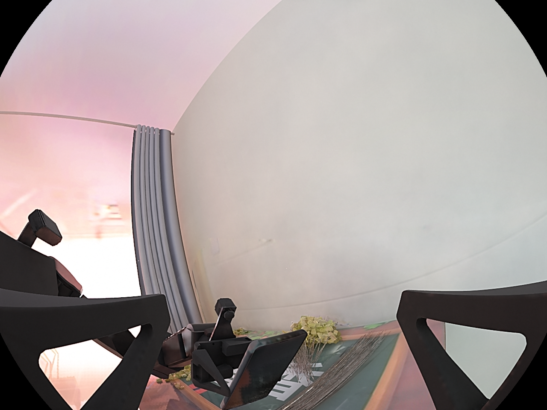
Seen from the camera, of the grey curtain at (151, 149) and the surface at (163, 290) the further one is the grey curtain at (151, 149).
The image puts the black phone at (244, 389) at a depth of 19 cm.
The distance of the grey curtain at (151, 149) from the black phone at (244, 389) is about 178 cm.
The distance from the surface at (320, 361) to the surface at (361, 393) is 22 cm.
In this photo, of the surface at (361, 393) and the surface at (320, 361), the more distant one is the surface at (320, 361).
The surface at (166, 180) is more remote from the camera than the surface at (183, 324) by 37 cm.
